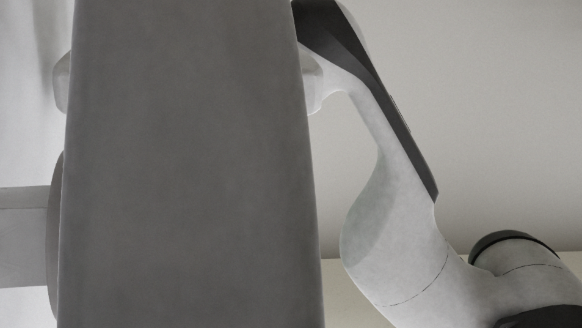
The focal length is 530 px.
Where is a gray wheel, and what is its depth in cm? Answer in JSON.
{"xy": [221, 316], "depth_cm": 7.5}
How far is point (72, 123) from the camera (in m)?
0.083
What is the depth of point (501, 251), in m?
0.617
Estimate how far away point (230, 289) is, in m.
0.076
